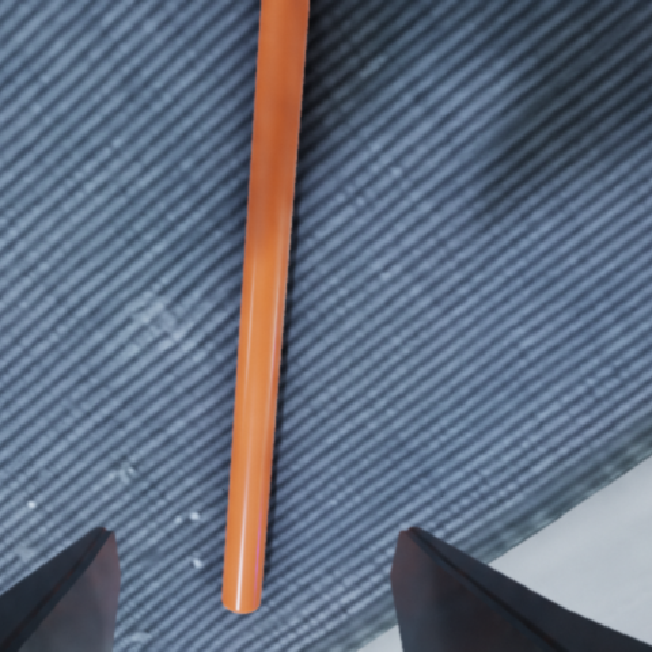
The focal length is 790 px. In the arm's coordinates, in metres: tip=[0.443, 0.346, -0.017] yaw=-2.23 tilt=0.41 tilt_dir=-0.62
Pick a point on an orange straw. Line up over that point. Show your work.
Orange straw: at (284, 107)
Going straight down, the gripper lands at: (251, 421)
Error right in the image ≈ 0.005 m
Error up in the image ≈ 0.059 m
Image right, in the arm's axes = (cos(yaw), sin(yaw)) = (cos(-2.23), sin(-2.23)) = (-0.612, -0.790)
Image up, in the arm's axes = (-sin(yaw), cos(yaw)) = (0.790, -0.612)
Move = error right × image right + error up × image up = 0.005 × (-0.612, -0.790) + 0.059 × (0.790, -0.612) = (0.044, -0.040) m
Goal = tip + move = (0.443, 0.346) + (0.044, -0.040) = (0.487, 0.306) m
Distance to move = √(0.044² + (-0.040)²) = 0.059 m
Lined up before the move (within 0.02 m)? 0.059 ≥ 0.02, so no
